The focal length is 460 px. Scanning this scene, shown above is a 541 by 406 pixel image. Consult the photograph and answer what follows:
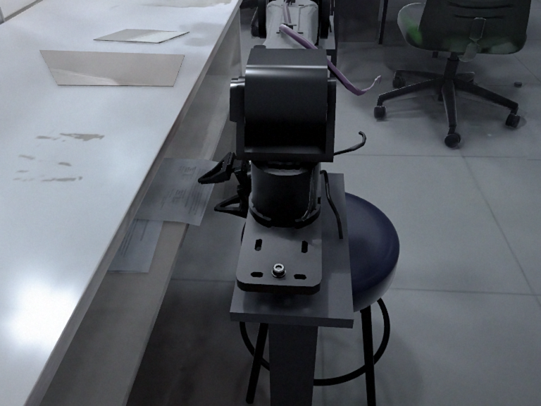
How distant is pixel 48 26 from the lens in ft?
3.315

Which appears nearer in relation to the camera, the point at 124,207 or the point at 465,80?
the point at 124,207

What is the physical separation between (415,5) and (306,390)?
1.939 metres

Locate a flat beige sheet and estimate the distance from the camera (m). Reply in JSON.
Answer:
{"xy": [151, 68], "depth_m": 0.811}

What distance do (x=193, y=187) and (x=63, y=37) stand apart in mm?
417

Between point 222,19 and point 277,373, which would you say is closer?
point 277,373

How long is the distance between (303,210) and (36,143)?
1.345ft

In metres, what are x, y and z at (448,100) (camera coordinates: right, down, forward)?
(0.766, -0.441, 1.972)

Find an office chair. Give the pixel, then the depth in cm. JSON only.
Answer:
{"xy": [429, 32], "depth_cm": 177.6}

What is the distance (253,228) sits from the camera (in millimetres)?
419

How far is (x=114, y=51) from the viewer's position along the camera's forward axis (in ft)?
2.908

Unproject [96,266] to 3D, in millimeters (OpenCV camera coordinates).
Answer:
(-166, 60, 437)

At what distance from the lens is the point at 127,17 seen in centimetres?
105.7

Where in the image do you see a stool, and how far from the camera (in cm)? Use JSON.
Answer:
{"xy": [372, 282], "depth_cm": 81.1}

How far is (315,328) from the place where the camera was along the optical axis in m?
0.512

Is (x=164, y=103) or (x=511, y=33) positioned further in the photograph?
(x=511, y=33)

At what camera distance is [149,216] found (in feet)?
2.783

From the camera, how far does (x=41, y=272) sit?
431 millimetres

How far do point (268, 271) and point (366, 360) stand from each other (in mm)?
670

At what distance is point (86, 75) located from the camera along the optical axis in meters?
0.788
